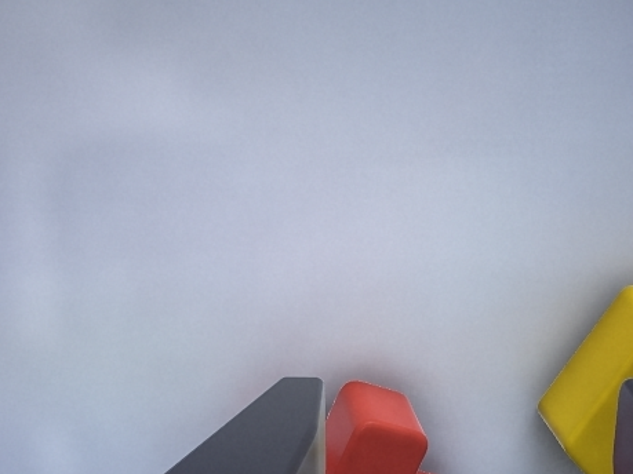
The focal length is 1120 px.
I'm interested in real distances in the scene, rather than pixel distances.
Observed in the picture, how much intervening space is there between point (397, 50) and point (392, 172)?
0.016 meters

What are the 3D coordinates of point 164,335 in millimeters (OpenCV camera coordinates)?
(-20, 13, 150)

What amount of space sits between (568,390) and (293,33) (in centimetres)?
6.3

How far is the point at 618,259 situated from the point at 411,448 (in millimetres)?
40

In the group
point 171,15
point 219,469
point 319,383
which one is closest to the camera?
point 219,469

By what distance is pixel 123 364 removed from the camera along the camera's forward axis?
15.0 cm

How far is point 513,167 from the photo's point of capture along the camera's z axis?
0.149 meters

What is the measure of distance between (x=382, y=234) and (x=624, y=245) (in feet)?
0.114

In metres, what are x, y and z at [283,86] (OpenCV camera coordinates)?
(-0.004, -0.019, 0.140)

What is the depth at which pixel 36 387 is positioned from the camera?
0.491ft

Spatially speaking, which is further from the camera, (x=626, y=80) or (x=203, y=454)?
(x=626, y=80)

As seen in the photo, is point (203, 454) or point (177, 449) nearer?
point (203, 454)

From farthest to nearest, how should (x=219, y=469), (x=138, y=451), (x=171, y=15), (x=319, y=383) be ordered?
(x=138, y=451) > (x=171, y=15) > (x=319, y=383) > (x=219, y=469)

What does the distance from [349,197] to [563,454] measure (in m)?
0.054

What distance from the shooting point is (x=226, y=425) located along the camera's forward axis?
9.2cm

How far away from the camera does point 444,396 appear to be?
160mm

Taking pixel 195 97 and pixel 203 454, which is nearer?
pixel 203 454

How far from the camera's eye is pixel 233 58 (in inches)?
5.43

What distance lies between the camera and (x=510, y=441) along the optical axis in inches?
6.49

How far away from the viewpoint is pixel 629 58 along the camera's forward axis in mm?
146

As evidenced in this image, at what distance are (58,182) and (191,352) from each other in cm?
2.9

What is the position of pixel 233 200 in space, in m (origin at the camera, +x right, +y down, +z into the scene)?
(-0.011, -0.005, 0.145)

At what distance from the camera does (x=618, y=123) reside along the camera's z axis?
149mm
